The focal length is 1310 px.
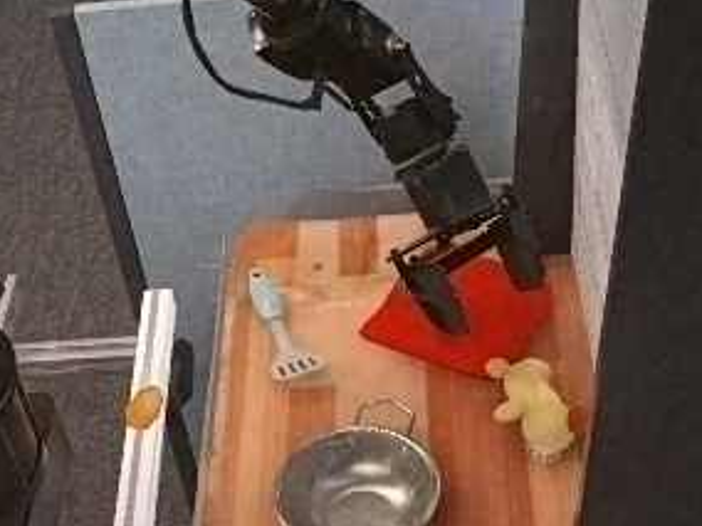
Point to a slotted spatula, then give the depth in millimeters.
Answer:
(287, 351), 869 millimeters

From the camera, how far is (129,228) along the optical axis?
1074 millimetres

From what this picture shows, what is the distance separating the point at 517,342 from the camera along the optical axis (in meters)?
0.849

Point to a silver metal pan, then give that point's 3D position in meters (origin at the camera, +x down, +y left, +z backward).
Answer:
[349,500], at (0.141, 0.001, -0.772)

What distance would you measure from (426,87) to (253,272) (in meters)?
0.204

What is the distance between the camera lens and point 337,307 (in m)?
0.901

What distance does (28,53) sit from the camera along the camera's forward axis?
7.241ft

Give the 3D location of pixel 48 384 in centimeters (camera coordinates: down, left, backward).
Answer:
(15.0, 37.4, -161.5)

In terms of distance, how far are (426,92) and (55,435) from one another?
12.03 inches

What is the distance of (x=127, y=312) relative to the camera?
1.701 m

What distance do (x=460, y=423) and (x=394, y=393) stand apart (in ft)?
0.165

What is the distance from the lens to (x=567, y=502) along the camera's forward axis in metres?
0.756

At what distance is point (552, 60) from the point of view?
821 mm

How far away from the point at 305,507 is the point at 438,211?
0.192 metres

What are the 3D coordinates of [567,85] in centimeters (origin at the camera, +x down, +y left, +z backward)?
(-11.1, -13.6, -83.0)

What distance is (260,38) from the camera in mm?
747

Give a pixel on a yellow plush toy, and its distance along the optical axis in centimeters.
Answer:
[542, 428], 77.0 centimeters
